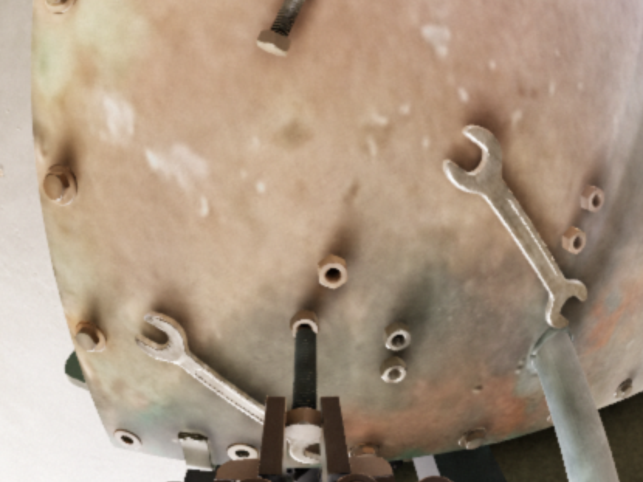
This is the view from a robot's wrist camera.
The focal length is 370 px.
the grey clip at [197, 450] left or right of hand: left
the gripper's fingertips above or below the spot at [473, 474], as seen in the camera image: above
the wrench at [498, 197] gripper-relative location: right 10.4 centimeters; up 6.8 centimeters; forward 7.1 centimeters
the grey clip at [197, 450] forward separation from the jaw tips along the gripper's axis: 8.7 centimeters
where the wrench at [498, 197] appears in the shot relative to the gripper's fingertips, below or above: above
